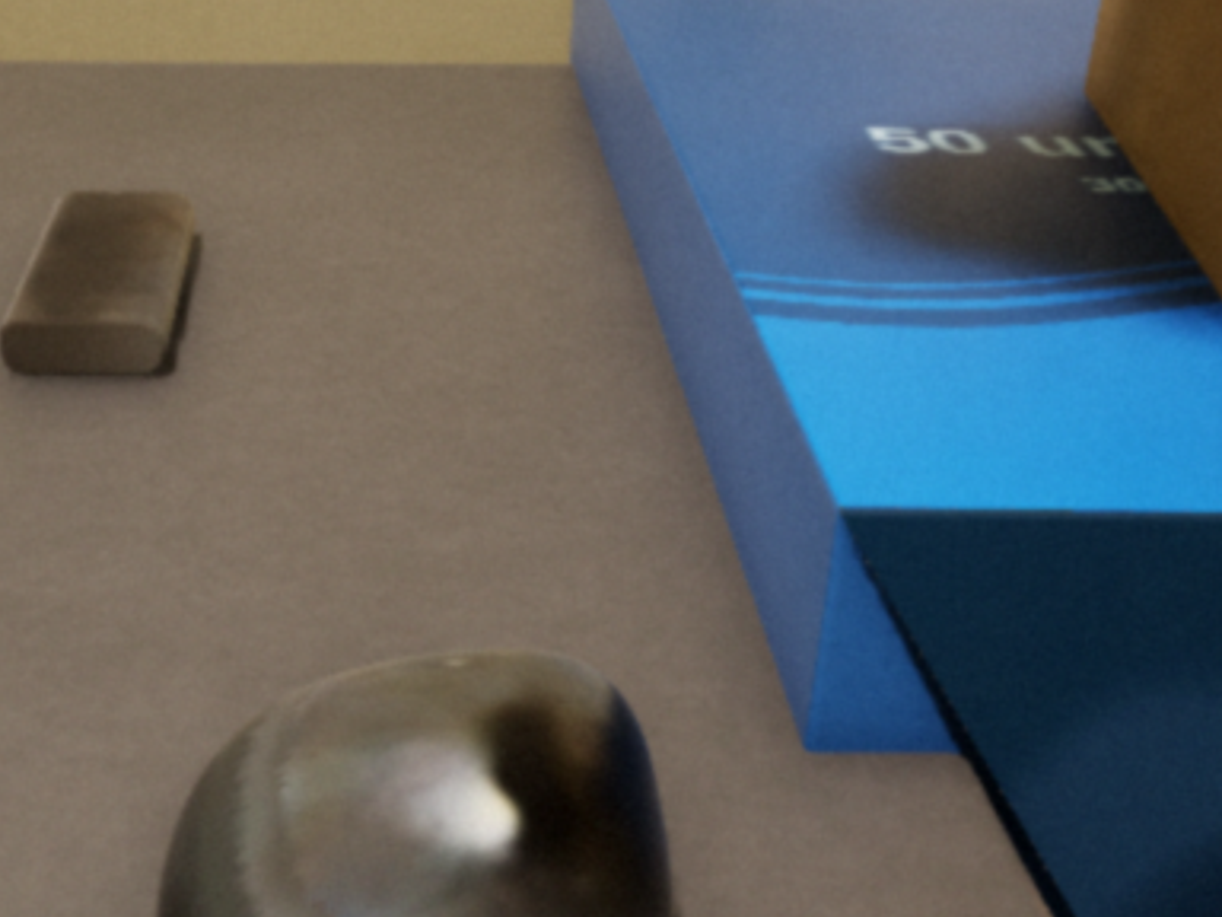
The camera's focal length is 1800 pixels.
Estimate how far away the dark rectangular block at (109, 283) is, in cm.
47.8
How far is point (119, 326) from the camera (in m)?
0.46
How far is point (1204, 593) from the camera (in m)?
0.32
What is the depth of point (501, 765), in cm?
27.2
